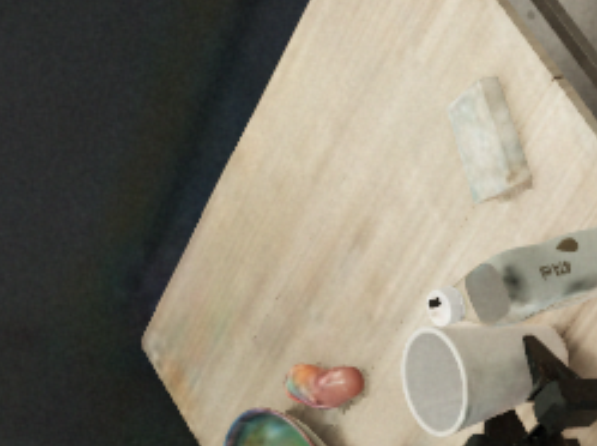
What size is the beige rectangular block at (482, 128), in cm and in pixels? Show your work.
True size ~ 10.4 cm
Edge pixels: (468, 86), (504, 194)
Apparent size = sqrt((504 - 468)**2 + (194 - 86)**2) = 114 px
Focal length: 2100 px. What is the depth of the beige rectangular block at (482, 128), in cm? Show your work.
Depth = focal length * true size / apparent size = 2100 * 10.4 / 114 = 191.6 cm
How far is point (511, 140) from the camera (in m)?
1.917
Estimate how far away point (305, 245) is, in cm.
221.4
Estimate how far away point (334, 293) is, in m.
2.190
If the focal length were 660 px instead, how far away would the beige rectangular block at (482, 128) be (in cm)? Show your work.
Depth = focal length * true size / apparent size = 660 * 10.4 / 114 = 60.2 cm
